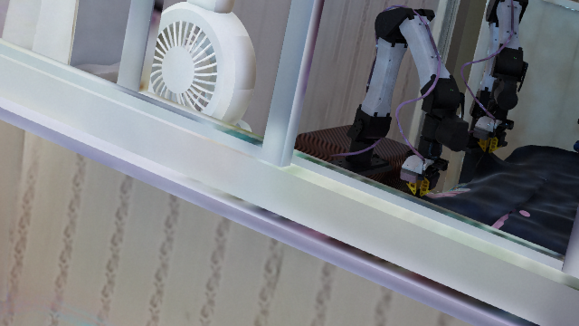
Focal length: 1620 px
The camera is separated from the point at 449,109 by 3.8m.
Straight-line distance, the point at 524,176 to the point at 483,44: 1.3m.
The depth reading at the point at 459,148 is 3.8m.
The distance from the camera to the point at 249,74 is 2.8m.
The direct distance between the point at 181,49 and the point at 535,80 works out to 2.9m.
